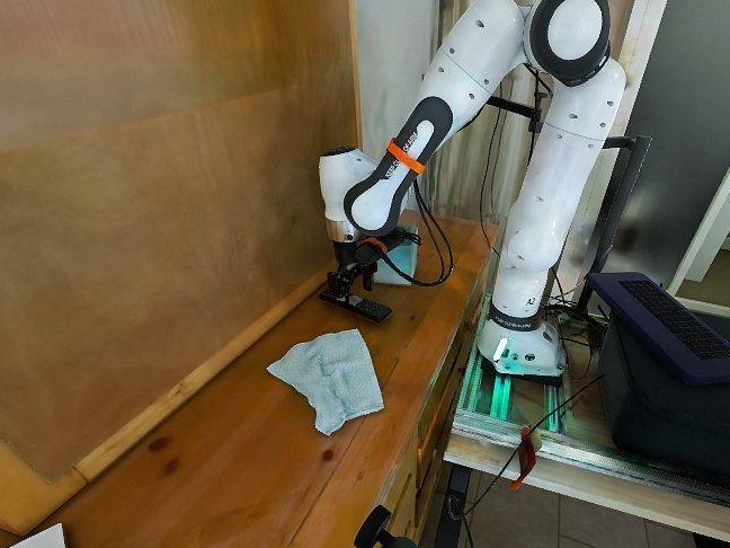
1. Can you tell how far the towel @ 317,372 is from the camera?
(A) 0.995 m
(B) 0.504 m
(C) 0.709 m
(C)
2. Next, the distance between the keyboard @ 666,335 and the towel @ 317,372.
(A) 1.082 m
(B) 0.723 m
(B)
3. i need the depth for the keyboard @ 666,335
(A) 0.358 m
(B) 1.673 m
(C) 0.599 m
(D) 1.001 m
(C)
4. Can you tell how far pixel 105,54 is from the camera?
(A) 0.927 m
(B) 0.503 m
(B)
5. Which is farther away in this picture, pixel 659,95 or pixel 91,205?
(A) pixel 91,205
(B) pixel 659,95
(B)
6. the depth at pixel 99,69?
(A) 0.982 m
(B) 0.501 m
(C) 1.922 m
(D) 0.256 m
(B)
